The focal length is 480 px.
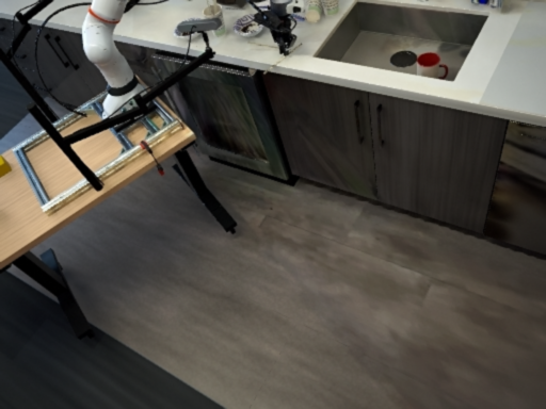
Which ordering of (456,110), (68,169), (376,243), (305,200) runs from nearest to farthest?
(456,110), (68,169), (376,243), (305,200)

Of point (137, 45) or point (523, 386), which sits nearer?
point (523, 386)

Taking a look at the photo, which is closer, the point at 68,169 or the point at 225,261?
the point at 68,169

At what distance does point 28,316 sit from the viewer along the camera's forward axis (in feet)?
8.38

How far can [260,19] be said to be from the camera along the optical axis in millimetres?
1801

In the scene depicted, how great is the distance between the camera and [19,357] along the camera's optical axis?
241.6cm

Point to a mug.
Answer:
[427,65]

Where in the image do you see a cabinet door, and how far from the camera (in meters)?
[459, 151], 1.800 meters

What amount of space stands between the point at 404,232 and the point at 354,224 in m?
0.25

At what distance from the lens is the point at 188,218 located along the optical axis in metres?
2.70

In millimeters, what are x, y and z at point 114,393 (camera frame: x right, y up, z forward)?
(-726, -868, 2186)

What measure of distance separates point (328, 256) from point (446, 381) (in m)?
0.76

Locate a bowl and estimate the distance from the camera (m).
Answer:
(246, 20), 2.156 m

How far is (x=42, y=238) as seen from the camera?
182.6cm

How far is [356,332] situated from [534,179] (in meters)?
0.95

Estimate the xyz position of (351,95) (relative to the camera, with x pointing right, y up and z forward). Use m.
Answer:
(0.306, 0.427, 1.865)

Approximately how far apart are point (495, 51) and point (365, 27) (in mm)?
676

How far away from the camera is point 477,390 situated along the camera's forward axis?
1853 millimetres

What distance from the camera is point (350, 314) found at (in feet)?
7.06

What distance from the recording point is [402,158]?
2.00 m
